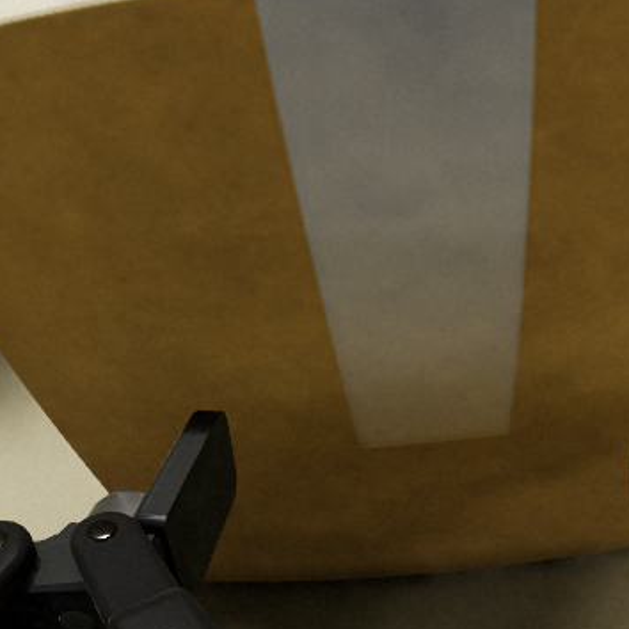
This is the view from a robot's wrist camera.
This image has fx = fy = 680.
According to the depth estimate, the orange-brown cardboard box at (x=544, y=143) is 13 centimeters from the camera.
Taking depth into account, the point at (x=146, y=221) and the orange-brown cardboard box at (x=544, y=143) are 9 centimeters apart.
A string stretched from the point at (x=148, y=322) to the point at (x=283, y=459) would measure 8 centimeters.
